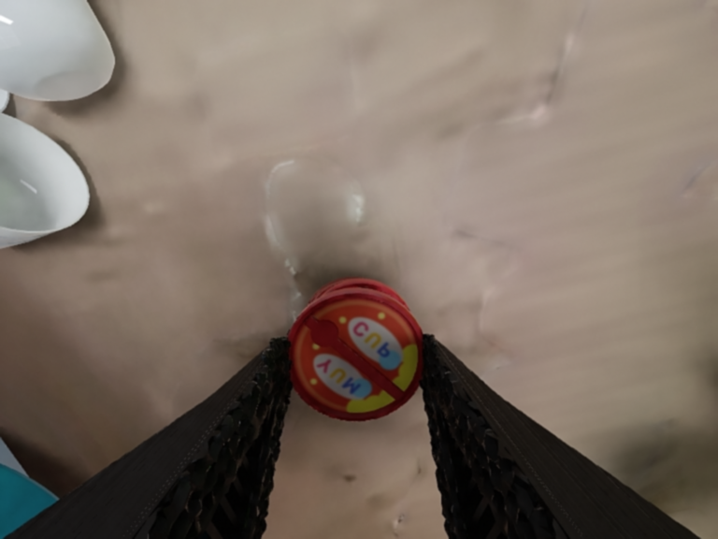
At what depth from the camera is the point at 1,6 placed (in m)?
0.080

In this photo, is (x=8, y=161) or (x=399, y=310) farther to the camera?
(x=8, y=161)

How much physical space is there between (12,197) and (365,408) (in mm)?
175

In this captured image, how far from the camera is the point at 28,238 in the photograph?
4.18 inches

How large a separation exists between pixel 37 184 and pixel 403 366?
17.9 cm

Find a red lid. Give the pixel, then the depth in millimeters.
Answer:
(351, 349), 94 millimeters

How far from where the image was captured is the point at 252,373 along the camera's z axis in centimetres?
7.0

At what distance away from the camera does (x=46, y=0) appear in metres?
0.086

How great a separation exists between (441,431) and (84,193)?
0.172 m

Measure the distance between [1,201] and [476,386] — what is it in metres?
0.196

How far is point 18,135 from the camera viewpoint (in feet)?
0.358

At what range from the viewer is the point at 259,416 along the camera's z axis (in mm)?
68

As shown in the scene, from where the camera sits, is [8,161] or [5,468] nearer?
[8,161]

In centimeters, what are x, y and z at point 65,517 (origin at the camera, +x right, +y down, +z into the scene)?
(-3.8, 3.2, 3.5)

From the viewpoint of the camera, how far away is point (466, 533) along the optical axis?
62 mm

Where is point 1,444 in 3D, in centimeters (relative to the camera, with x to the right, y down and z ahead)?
(-19.9, 9.7, 15.1)

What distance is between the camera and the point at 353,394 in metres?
0.098

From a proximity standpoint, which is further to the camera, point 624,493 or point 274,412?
point 274,412
